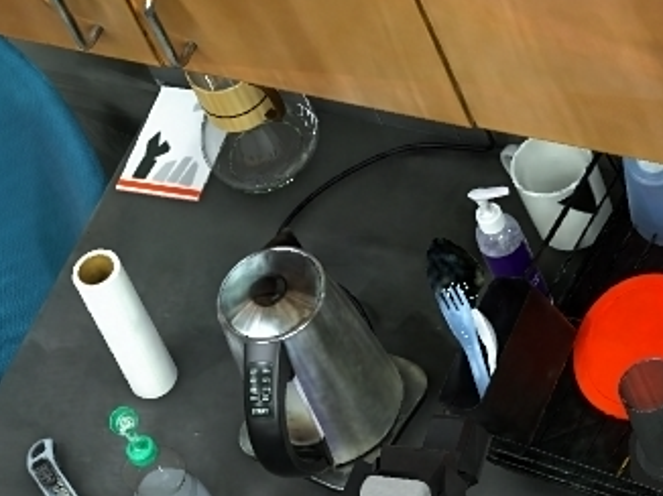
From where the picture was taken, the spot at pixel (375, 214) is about 15.7 feet away.
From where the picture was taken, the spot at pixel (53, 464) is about 15.4 feet away.
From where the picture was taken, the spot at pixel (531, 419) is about 14.7 feet away.
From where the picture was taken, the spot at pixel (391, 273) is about 15.5 feet away.
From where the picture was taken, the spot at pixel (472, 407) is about 14.7 feet away.
